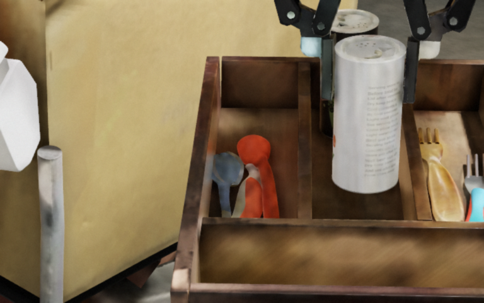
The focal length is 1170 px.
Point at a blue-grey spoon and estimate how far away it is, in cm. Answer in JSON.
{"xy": [225, 166], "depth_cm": 82.3}
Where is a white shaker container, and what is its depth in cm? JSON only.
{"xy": [378, 126], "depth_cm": 69.5}
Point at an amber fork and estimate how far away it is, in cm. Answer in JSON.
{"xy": [442, 189], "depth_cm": 79.6}
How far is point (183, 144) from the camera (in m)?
1.20
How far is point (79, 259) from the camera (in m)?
1.14
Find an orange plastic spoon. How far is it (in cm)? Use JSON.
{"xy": [254, 149], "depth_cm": 83.0}
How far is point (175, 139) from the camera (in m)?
1.19
